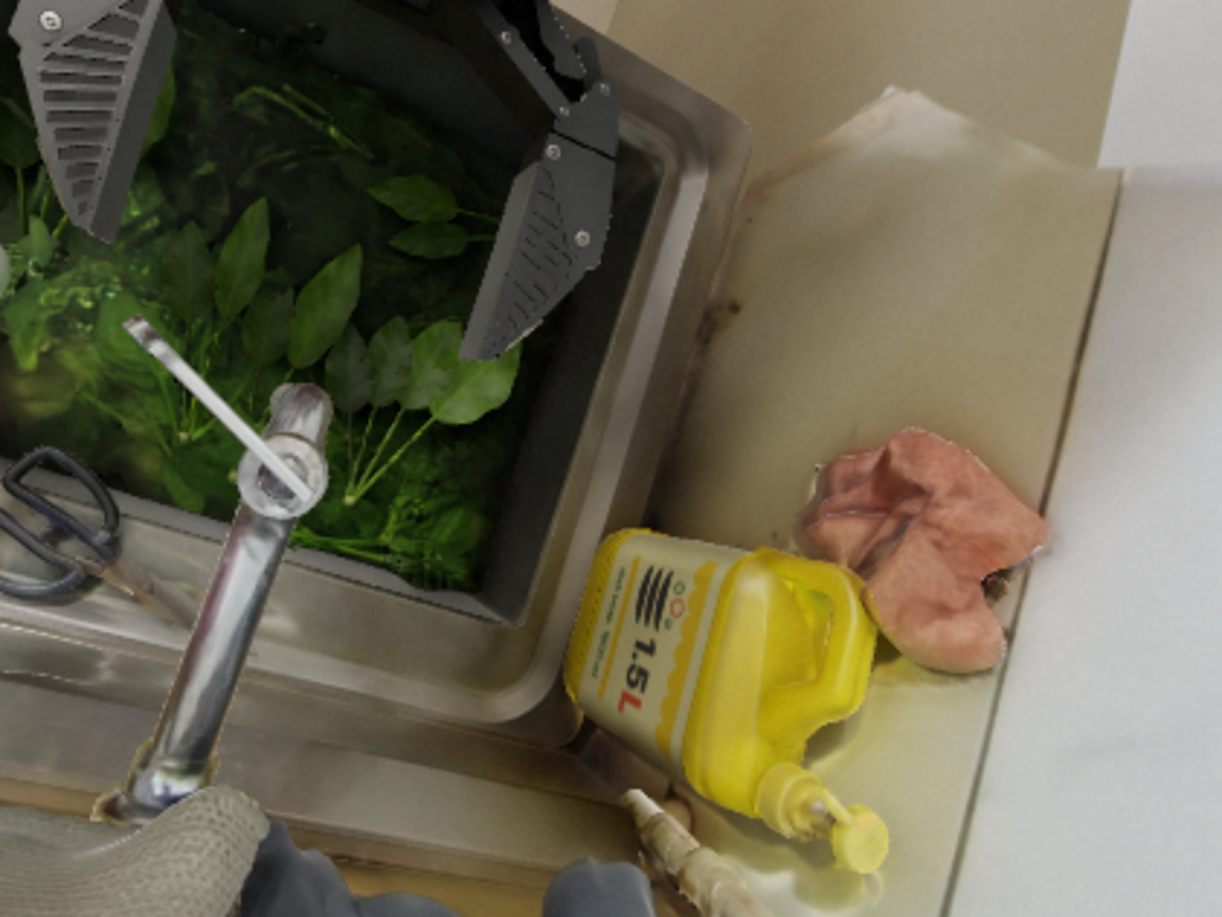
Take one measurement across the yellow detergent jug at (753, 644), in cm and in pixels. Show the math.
Actual span ≈ 14.2 cm
Edges: (714, 803), (777, 548)
Span in pixels = √((777 - 714)² + (803 - 548)²) = 263 px
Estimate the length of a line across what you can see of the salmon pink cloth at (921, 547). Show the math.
Actual span ≈ 9.0 cm
Edges: (865, 609), (991, 473)
Span in pixels = √((991 - 865)² + (609 - 473)²) = 185 px
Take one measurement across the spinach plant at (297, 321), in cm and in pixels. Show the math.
Actual span ≈ 6.1 cm
Edges: (276, 297), (324, 353)
Span in pixels = √((324 - 276)² + (353 - 297)²) = 74 px
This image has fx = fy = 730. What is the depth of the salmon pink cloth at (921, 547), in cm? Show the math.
Distance = focal length × actual span / span in pixels = 730 × 9.0 / 185 = 35.5 cm
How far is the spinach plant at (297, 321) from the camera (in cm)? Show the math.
Distance = focal length × actual span / span in pixels = 730 × 6.1 / 74 = 60.2 cm
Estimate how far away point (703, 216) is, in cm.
62.2
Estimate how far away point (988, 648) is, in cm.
33.3
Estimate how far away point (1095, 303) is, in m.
0.359
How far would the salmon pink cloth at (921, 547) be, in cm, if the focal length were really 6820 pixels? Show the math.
Distance = focal length × actual span / span in pixels = 6820 × 9.0 / 185 = 331.8 cm
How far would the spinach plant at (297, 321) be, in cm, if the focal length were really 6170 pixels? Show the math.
Distance = focal length × actual span / span in pixels = 6170 × 6.1 / 74 = 508.6 cm
